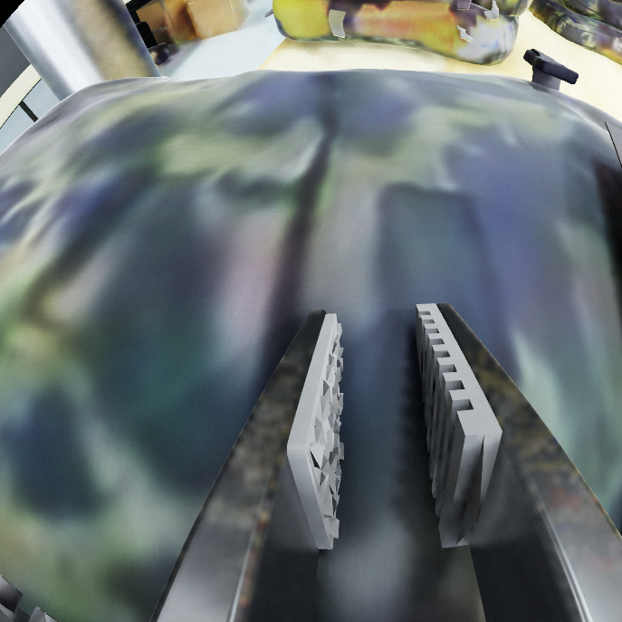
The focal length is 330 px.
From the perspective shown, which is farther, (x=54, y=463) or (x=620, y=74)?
(x=620, y=74)

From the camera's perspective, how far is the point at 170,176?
0.110m

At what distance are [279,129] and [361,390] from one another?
0.348 feet

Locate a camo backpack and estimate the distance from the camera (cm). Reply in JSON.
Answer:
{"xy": [490, 39], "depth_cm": 36.3}

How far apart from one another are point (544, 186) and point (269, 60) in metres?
0.638

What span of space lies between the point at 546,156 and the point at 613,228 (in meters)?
0.041

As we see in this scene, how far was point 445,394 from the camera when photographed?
38mm

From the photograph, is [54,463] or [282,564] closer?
[282,564]

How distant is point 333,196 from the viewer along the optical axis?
0.309ft

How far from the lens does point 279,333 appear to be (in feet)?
0.237

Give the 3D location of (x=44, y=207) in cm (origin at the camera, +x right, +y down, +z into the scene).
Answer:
(-10.9, -4.1, 9.8)

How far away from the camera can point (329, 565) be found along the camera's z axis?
44mm

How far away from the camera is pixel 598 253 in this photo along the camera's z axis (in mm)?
73

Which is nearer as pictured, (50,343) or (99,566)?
(99,566)

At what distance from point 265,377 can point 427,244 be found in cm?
5.2

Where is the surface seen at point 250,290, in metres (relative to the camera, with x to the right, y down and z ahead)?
(-0.015, -0.005, 0.080)

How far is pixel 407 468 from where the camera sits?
5.0 cm

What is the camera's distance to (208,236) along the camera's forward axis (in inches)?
3.61
